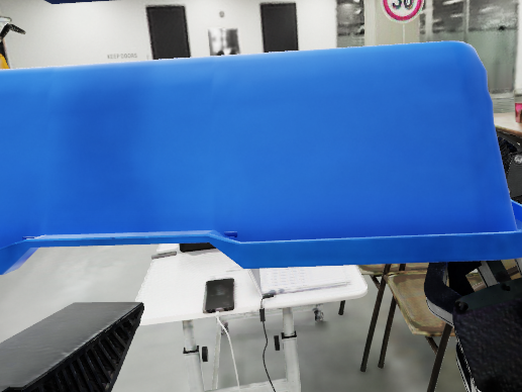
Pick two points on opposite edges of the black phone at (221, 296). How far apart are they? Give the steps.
Real size ≈ 7.7 cm
Edges: (204, 296), (234, 296)
Size in pixels = 234 - 204 = 30 px
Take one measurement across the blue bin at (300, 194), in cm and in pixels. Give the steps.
Real size ≈ 8.2 cm
Edges: (238, 54), (246, 268)
Size in pixels = √((246 - 238)² + (268 - 54)²) = 214 px
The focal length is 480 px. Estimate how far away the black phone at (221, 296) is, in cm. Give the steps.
Depth = focal length × real size / size in pixels = 480 × 7.7 / 30 = 123.2 cm
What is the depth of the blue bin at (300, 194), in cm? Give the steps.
Depth = focal length × real size / size in pixels = 480 × 8.2 / 214 = 18.4 cm
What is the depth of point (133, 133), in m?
0.185
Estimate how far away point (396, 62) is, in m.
0.180
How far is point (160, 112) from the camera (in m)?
0.185
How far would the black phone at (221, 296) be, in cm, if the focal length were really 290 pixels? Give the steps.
Depth = focal length × real size / size in pixels = 290 × 7.7 / 30 = 74.4 cm
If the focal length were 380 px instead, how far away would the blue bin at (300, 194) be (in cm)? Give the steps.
Depth = focal length × real size / size in pixels = 380 × 8.2 / 214 = 14.6 cm
